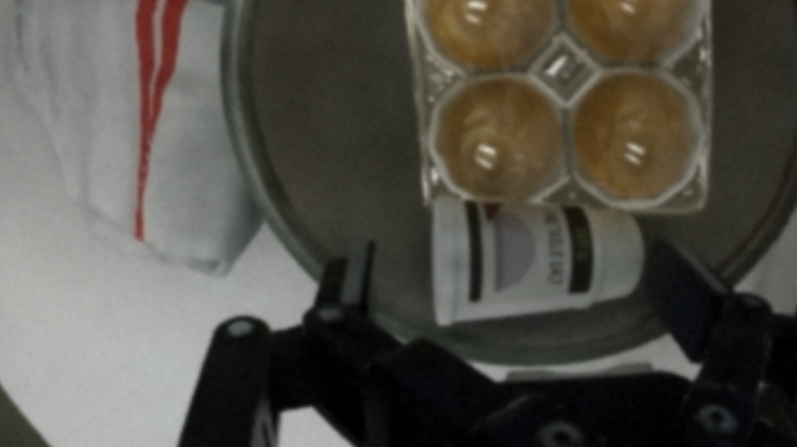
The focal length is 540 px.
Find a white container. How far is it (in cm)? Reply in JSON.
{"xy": [521, 256], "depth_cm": 15.8}
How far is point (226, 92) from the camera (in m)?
0.165
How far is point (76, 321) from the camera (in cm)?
32.4
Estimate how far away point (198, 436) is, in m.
0.075
